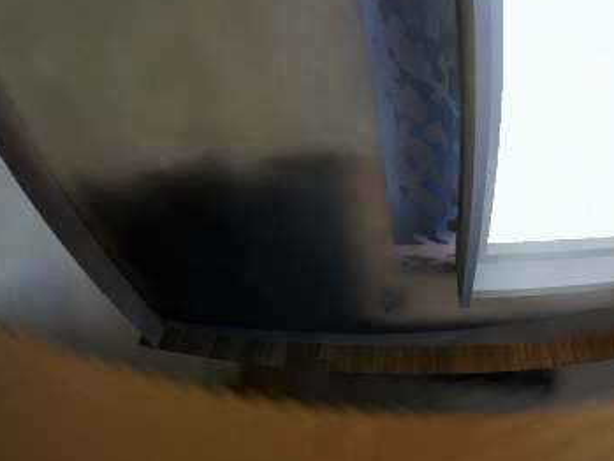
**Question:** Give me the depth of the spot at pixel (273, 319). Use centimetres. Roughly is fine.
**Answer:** 123 centimeters.

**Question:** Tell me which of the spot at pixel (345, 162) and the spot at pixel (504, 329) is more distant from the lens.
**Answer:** The spot at pixel (504, 329).

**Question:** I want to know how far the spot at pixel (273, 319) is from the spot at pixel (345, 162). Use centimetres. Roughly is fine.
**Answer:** 68 centimeters.

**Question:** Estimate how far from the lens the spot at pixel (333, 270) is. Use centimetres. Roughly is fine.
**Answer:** 98 centimeters.

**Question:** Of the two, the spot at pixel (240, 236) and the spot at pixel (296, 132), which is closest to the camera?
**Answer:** The spot at pixel (296, 132).

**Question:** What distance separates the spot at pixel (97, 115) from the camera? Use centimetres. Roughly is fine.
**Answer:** 76 centimeters.

